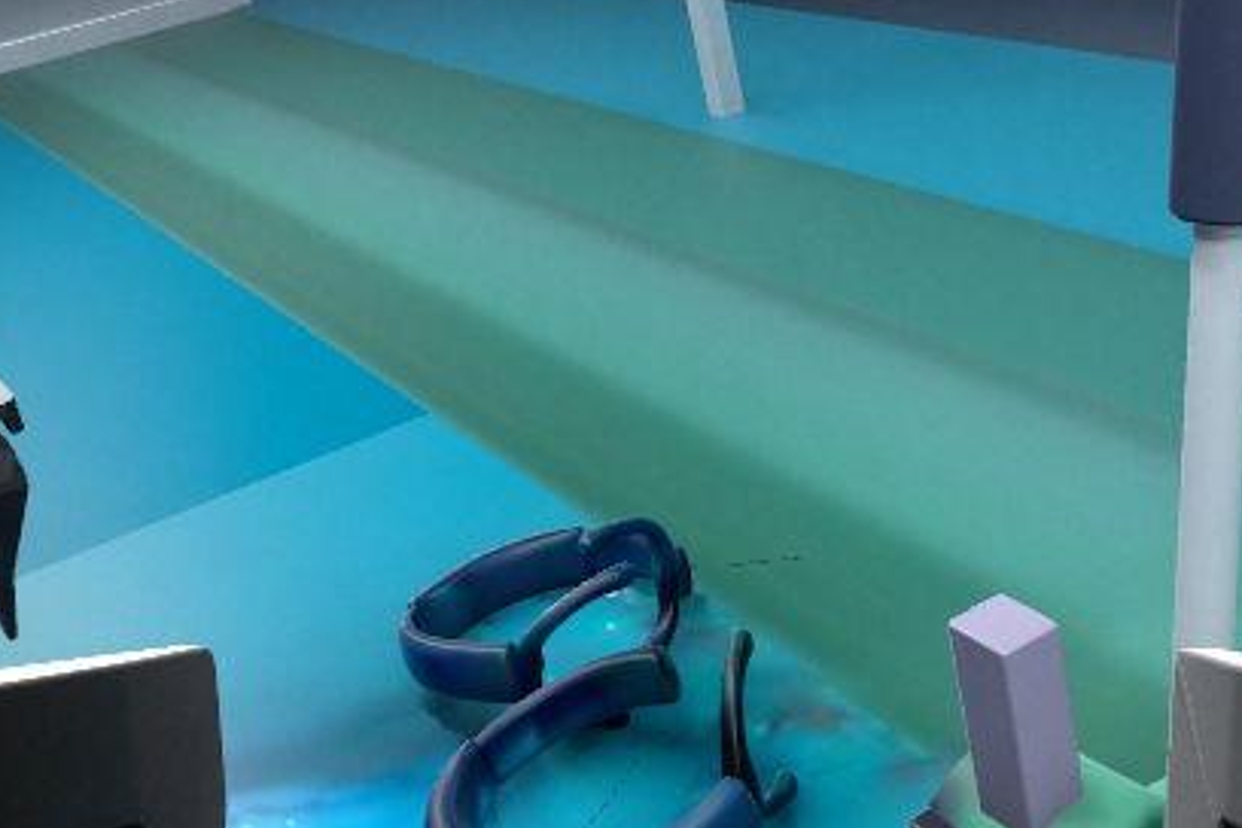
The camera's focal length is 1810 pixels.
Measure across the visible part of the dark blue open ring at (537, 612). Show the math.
Physical size ≈ 15.4 cm
Opposite edges: (405, 662), (687, 558)
Size in the image = √((687 − 405)² + (662 − 558)²) = 301 px
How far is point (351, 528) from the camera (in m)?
1.172
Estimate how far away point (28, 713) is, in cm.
9.8
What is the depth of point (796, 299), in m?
1.421
